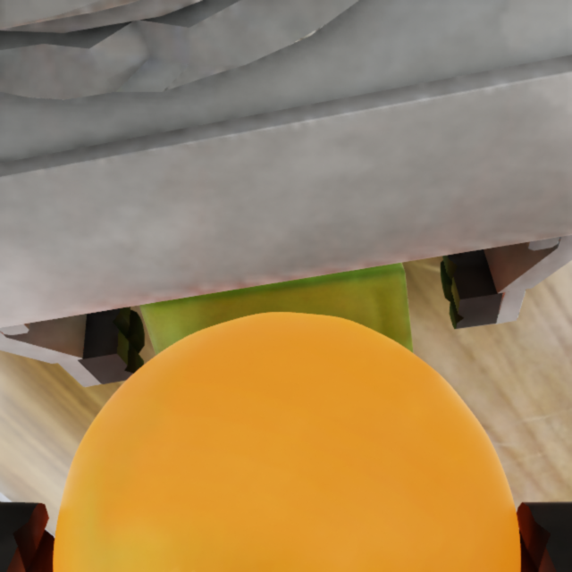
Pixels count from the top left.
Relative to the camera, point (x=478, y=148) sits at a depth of 9.0 centimeters.
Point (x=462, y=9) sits 7.5 centimeters from the camera.
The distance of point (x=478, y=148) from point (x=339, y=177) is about 2.0 centimeters.
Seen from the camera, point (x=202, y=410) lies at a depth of 8.8 centimeters.
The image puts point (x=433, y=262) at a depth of 19.3 centimeters.
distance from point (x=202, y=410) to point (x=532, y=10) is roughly 6.4 centimeters
